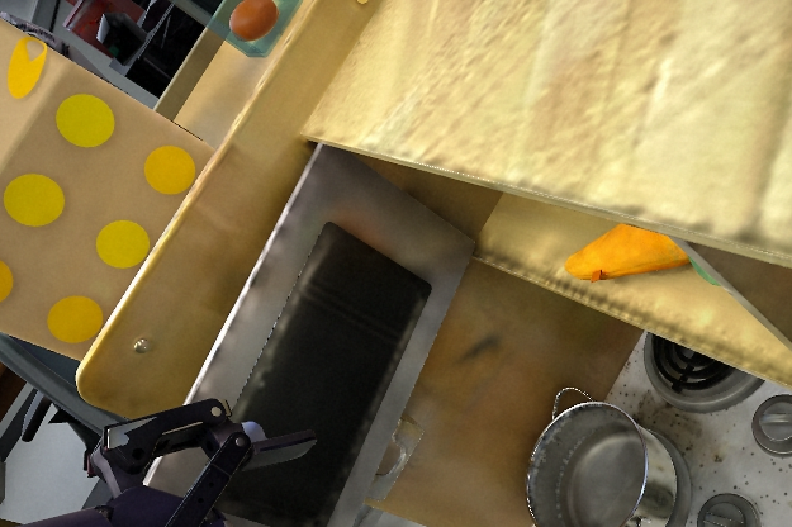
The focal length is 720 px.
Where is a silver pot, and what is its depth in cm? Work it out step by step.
Location: (589, 484)
Endpoints: (532, 450), (671, 512)
Apparent span = √((671 - 532)² + (512 - 450)²) = 152 px
Actual span ≈ 13.5 cm
Depth = focal length · actual span / apparent span = 720 · 13.5 / 152 = 63.9 cm
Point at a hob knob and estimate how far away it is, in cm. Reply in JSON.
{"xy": [720, 522], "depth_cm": 58.5}
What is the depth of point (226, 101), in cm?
60.4
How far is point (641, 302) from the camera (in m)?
0.454
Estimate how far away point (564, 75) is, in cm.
31.2
